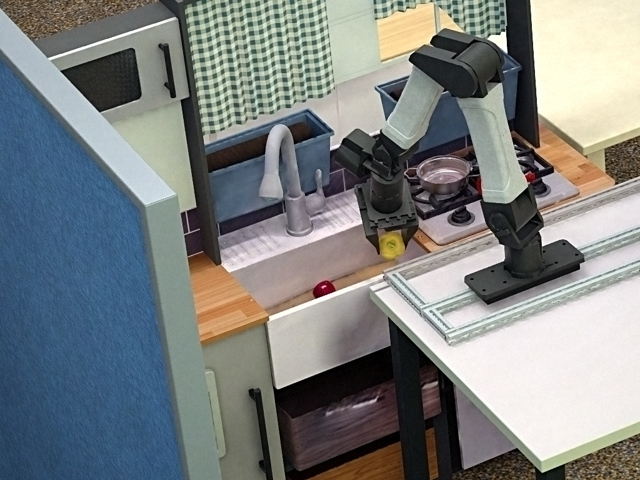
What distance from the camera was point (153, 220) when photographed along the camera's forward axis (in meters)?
2.93

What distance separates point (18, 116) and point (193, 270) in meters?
0.97

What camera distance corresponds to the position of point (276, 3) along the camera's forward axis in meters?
4.16

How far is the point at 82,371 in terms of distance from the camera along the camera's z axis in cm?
349.3

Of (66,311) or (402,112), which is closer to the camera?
(66,311)

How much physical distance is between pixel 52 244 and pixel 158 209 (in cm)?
52.0

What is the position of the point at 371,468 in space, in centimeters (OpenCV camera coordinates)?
(9.4, 41.8, 442.5)

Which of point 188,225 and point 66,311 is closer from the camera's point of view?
point 66,311

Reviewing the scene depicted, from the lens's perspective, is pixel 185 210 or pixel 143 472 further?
pixel 185 210

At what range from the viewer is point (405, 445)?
13.879 feet

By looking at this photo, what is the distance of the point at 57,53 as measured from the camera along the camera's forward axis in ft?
12.94

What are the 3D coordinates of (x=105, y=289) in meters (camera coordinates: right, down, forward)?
(-0.287, 0.065, 3.225)

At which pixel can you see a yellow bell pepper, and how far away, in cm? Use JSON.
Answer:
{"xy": [390, 240], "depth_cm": 423.7}

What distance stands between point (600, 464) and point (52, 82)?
1726 millimetres

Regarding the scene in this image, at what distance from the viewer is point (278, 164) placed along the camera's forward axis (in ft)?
13.64

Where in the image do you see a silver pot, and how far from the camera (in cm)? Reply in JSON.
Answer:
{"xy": [454, 170], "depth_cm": 438.5}

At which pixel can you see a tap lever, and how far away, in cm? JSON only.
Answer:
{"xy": [315, 197], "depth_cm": 431.3}

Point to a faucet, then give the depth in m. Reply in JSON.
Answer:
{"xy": [269, 189], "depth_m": 4.140}

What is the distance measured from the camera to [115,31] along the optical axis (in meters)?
3.99

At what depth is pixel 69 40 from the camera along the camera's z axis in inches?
156.56

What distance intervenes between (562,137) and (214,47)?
2.648ft
